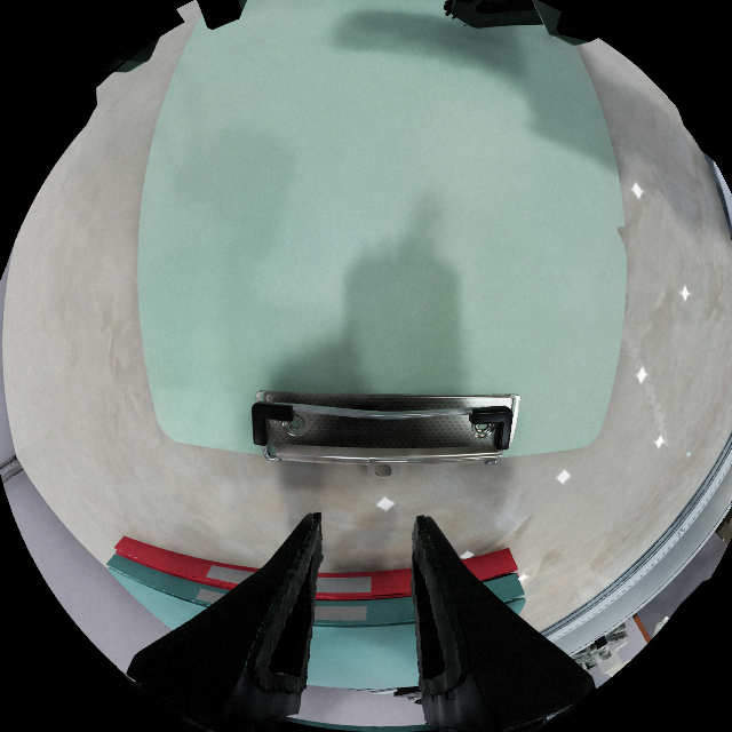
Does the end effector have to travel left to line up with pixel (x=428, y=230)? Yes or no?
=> No
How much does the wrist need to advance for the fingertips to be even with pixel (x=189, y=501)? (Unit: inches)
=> ~0.9 inches
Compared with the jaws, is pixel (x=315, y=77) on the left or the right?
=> Left
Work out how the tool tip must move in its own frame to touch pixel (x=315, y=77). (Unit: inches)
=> 0.9 inches left; 6.8 inches up; 1.6 inches forward
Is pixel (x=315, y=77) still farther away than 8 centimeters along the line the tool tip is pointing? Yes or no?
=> No
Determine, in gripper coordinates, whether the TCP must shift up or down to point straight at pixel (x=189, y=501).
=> Down
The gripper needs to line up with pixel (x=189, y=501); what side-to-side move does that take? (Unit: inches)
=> 4.1 inches left
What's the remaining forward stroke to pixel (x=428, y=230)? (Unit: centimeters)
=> ~3.4 centimeters
